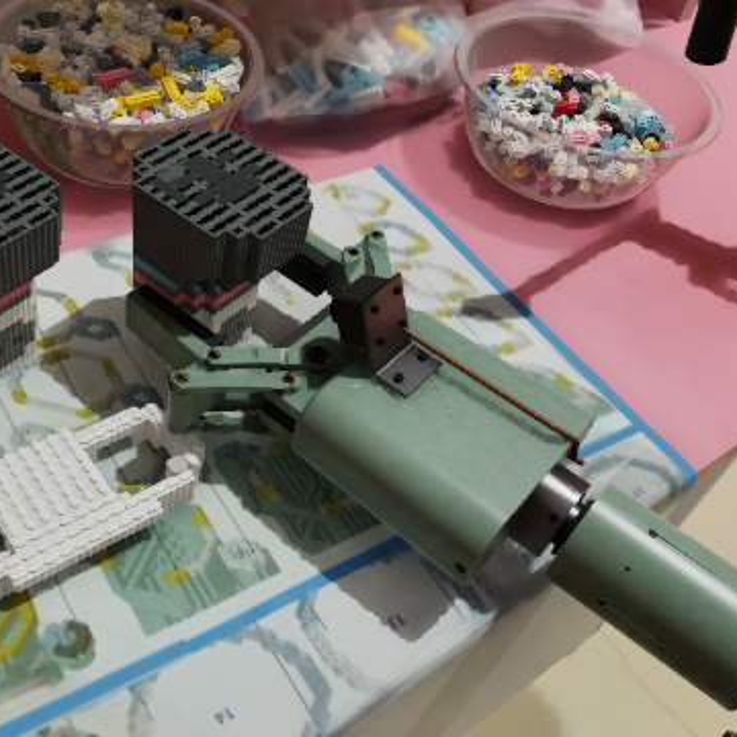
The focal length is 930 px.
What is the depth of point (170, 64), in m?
0.555
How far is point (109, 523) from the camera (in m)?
0.386
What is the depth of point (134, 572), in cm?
38.9
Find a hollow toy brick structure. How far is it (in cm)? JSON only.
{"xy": [203, 209], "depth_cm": 39.3}
